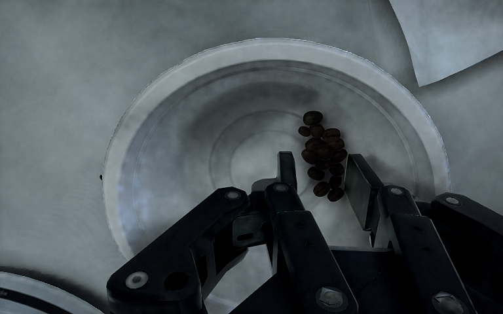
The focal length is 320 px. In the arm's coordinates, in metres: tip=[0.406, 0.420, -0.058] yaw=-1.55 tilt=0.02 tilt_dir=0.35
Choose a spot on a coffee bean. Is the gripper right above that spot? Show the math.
Coffee bean: pixel (312, 142)
Spot straight below the gripper: (314, 157)
Error right in the picture: about -0.002 m
Error up in the picture: about 0.008 m
Picture right, in the arm's axes = (cos(yaw), sin(yaw)) = (cos(-1.55), sin(-1.55)) = (0.021, -1.000)
Picture up, in the arm's axes = (-sin(yaw), cos(yaw)) = (1.000, 0.021)
Move = error right * picture right + error up * picture up = -0.002 * (0.021, -1.000) + 0.008 * (1.000, 0.021) = (0.008, 0.002) m
Goal = tip + move = (0.406, 0.420) + (0.008, 0.002) = (0.414, 0.422) m
Distance to move = sqrt(0.008^2 + 0.002^2) = 0.008 m
Lined up (within 0.02 m)? 0.008 < 0.02, so yes
